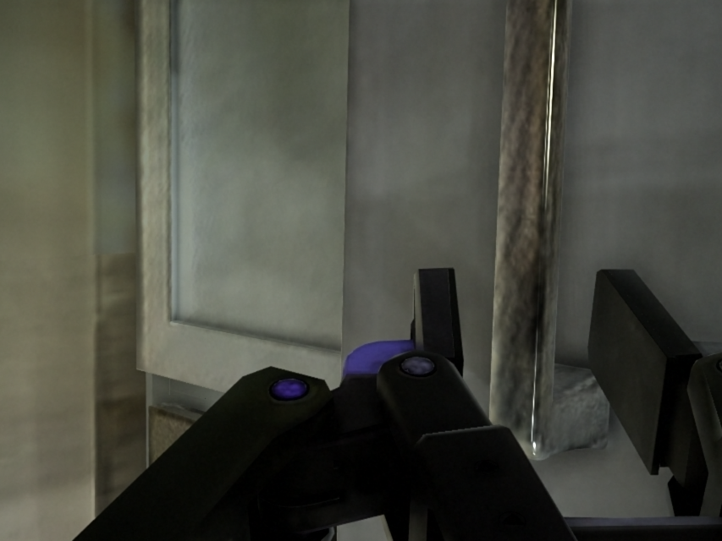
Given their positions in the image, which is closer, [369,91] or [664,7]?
[664,7]

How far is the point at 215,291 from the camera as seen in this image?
81.8 centimetres

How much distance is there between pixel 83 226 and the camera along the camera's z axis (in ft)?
3.184

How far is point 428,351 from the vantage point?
5.27 inches

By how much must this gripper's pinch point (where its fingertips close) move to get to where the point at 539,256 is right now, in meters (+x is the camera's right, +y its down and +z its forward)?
(0.004, -0.011, 0.005)

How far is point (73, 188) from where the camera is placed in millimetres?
957

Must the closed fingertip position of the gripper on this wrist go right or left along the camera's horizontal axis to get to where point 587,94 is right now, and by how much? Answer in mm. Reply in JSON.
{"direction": "right", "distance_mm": 21}

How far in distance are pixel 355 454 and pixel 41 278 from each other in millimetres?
890

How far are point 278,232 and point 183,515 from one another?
66.6 centimetres

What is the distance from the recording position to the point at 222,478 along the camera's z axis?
0.331 feet

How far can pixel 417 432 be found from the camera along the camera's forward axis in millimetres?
108

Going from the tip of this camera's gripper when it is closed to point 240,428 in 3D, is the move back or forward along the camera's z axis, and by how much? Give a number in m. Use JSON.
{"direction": "back", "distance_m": 0.060}

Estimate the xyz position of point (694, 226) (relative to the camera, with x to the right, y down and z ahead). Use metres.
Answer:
(0.073, -0.010, 0.184)

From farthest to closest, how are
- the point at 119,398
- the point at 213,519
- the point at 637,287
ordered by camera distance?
the point at 119,398 > the point at 637,287 > the point at 213,519

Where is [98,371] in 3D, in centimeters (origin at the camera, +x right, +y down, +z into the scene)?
(-30.8, 11.9, 100.2)

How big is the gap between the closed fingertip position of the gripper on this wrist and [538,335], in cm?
1.0

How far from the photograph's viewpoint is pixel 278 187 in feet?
2.468

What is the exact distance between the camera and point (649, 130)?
18.9 cm

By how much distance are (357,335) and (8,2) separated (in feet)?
2.586

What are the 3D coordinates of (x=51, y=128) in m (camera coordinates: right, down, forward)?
(-0.338, -0.155, 0.931)

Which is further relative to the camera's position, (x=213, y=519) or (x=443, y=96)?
(x=443, y=96)

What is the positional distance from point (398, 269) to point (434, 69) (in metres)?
0.056

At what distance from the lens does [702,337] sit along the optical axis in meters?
0.184

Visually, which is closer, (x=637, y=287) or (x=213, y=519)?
(x=213, y=519)

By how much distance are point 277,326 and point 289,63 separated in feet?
0.761

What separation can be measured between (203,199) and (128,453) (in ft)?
1.282

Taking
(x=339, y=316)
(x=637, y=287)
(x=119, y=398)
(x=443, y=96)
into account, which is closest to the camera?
(x=637, y=287)
